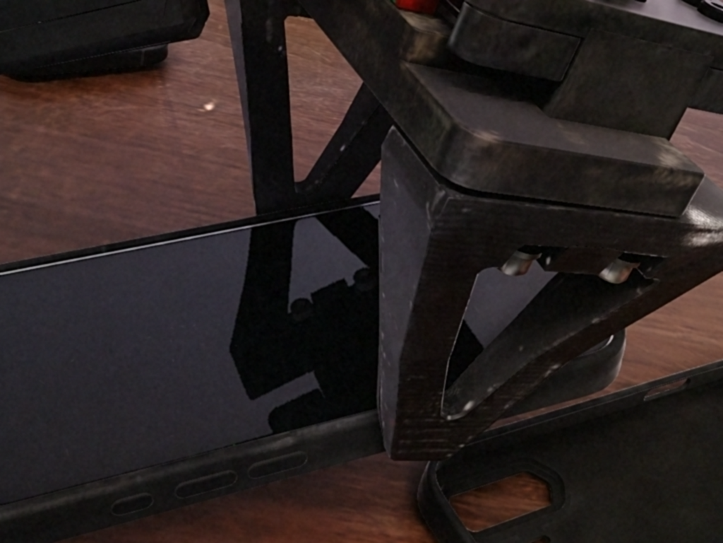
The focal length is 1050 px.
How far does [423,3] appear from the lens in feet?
0.542

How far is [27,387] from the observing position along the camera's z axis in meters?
0.213

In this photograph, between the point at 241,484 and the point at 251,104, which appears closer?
the point at 241,484

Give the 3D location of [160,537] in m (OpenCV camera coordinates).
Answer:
(-0.049, 0.065, 0.259)

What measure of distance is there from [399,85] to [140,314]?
9.8cm

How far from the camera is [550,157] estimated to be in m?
0.151

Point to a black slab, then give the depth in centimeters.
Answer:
[126,500], 19.4 centimeters

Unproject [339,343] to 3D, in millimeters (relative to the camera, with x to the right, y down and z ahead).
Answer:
(-5, 16, 228)

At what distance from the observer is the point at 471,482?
0.949 feet

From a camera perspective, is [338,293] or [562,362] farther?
[338,293]

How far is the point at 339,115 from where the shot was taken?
437 mm

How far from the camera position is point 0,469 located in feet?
0.642

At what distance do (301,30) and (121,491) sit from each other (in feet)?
1.099

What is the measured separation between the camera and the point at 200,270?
24.6 centimetres

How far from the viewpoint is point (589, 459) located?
0.996ft

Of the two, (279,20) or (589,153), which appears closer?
(589,153)

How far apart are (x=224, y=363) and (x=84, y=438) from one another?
1.32 inches

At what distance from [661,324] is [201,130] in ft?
0.610
